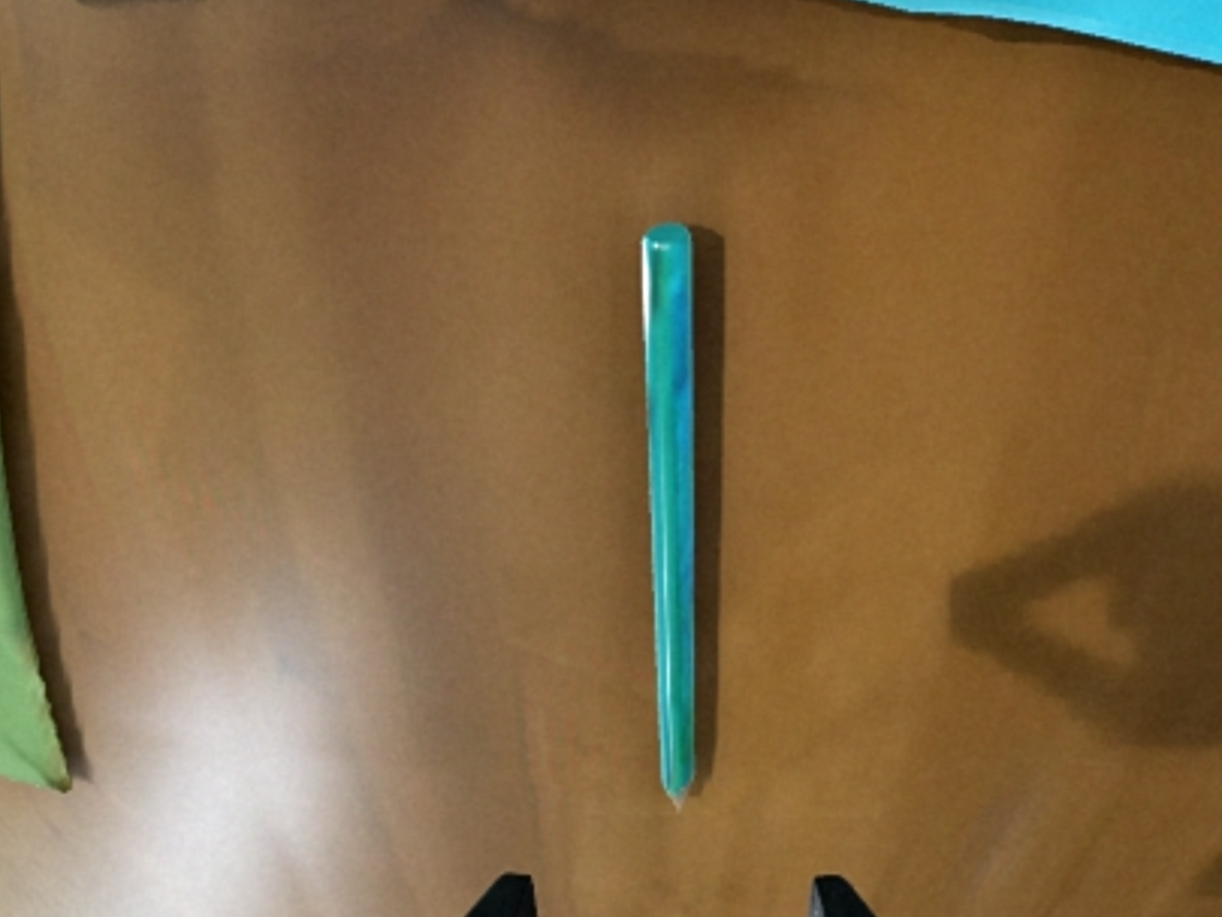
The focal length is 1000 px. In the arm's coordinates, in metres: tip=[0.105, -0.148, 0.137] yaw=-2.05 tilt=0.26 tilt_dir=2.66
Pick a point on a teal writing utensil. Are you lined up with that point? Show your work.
Teal writing utensil: at (680, 453)
Spot straight below the gripper: (677, 510)
Error right in the image ~ 0.000 m
Error up in the image ~ 0.010 m
Image right, in the arm's axes = (cos(yaw), sin(yaw)) = (cos(-2.05), sin(-2.05)) = (-0.461, -0.887)
Image up, in the arm's axes = (-sin(yaw), cos(yaw)) = (0.887, -0.461)
Move = error right * image right + error up * image up = 0.000 * (-0.461, -0.887) + 0.010 * (0.887, -0.461) = (0.009, -0.005) m
Target = tip + move = (0.105, -0.148) + (0.009, -0.005) = (0.114, -0.153) m
Length of the move = sqrt(0.009**2 + (-0.005)**2) = 0.010 m
Lined up (within 0.02 m)? 0.010 < 0.02, so yes
